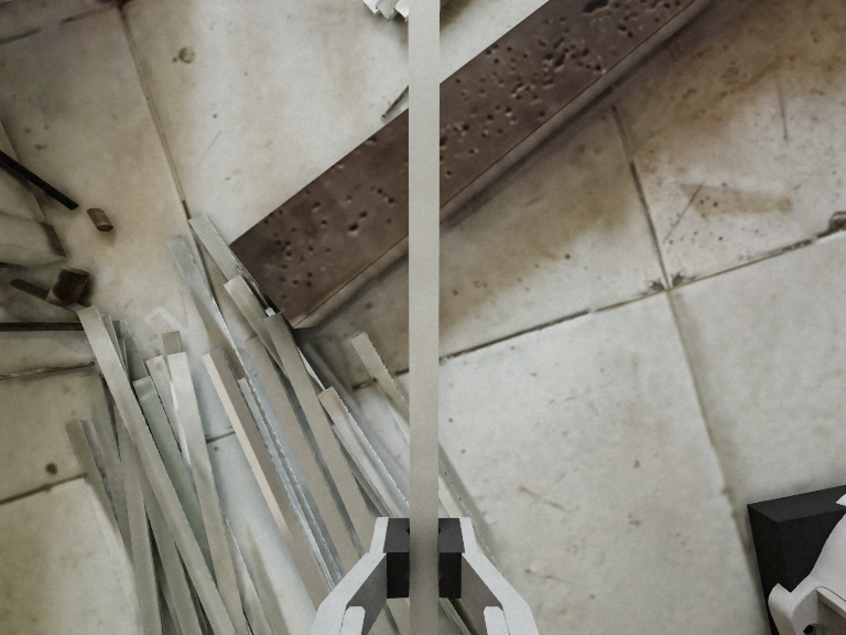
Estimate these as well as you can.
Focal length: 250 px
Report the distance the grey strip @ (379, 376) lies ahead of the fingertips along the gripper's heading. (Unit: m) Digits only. 0.066
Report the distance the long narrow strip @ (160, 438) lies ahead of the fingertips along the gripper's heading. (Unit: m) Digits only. 0.057
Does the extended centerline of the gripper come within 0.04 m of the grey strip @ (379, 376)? No
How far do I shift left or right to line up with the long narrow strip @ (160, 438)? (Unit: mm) 175 left
